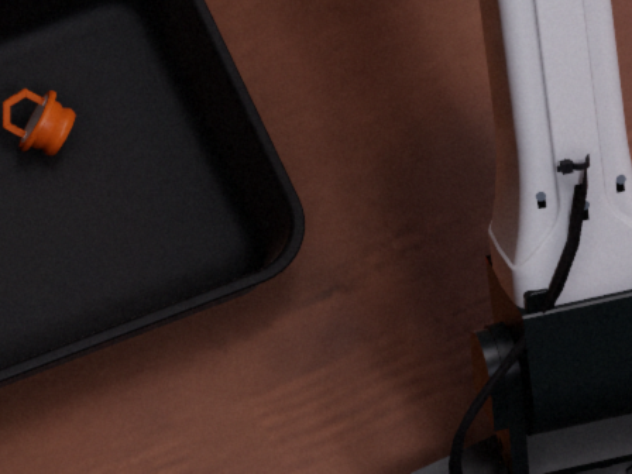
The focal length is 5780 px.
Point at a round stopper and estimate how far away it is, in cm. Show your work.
Pixel: (38, 130)
Edges: (2, 120), (73, 124)
Span in the image = √((73 − 2)² + (124 − 120)²) = 71 px
Actual span ≈ 3.2 cm
Distance from the camera = focal length × actual span / span in the image = 5780 × 3.2 / 71 = 260.5 cm
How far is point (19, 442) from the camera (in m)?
2.52
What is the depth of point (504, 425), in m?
2.39
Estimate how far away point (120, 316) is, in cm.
253.9
